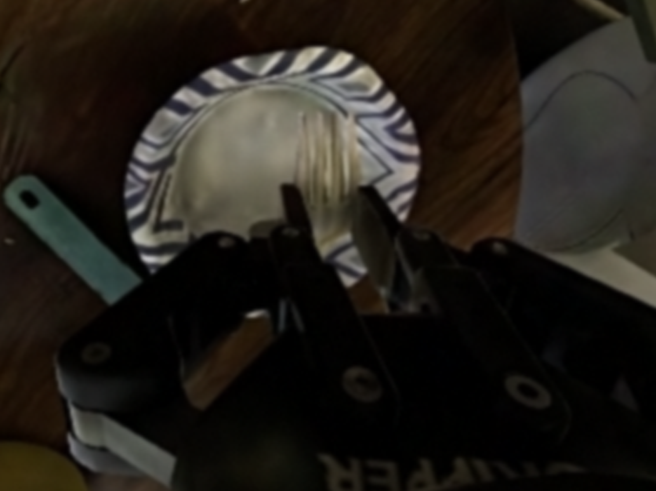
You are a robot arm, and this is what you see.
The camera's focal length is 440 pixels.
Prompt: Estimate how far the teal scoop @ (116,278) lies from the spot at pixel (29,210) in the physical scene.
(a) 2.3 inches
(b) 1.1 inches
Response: a

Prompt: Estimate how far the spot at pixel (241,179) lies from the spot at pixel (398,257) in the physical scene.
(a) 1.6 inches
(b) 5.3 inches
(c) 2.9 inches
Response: b

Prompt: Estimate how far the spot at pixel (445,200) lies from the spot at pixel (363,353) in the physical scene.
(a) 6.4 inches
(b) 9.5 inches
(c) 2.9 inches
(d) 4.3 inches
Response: b

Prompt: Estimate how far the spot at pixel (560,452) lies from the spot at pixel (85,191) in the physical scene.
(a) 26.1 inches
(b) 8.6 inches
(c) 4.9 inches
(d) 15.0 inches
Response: b

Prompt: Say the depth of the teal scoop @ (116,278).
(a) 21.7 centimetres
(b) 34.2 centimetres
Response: a

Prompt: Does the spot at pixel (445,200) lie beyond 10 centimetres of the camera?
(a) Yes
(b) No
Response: a

